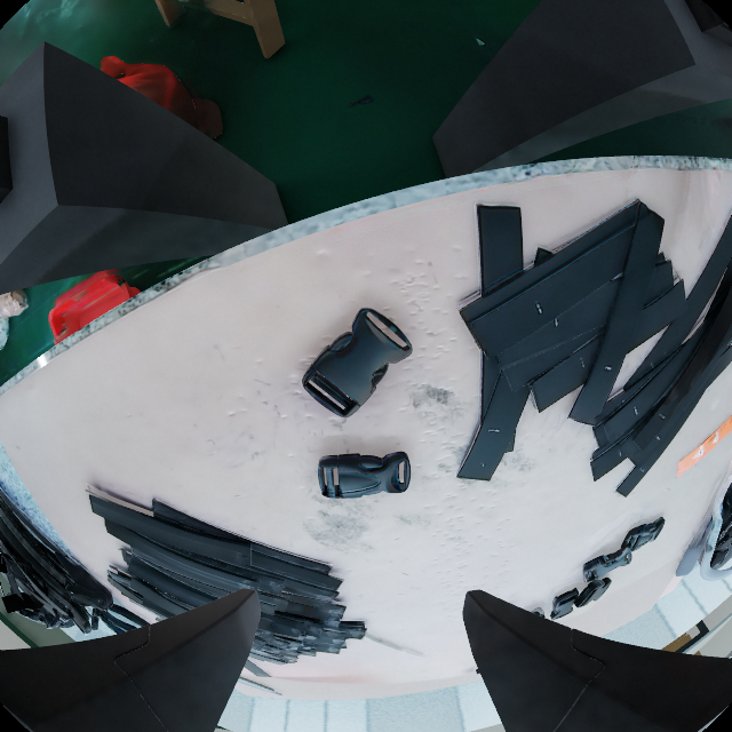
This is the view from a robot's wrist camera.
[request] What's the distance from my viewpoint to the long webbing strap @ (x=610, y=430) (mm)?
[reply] Depth: 165 mm.
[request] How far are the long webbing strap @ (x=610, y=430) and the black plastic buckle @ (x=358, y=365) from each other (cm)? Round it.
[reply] Around 15 cm.
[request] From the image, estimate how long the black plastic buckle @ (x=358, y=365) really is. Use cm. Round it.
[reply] That's around 5 cm.
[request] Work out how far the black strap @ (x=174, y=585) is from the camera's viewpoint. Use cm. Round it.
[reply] I'd estimate 20 cm.
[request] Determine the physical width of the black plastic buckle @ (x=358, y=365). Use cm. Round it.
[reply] Maybe 3 cm.
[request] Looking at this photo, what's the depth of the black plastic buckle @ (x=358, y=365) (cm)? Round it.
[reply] That's 14 cm.
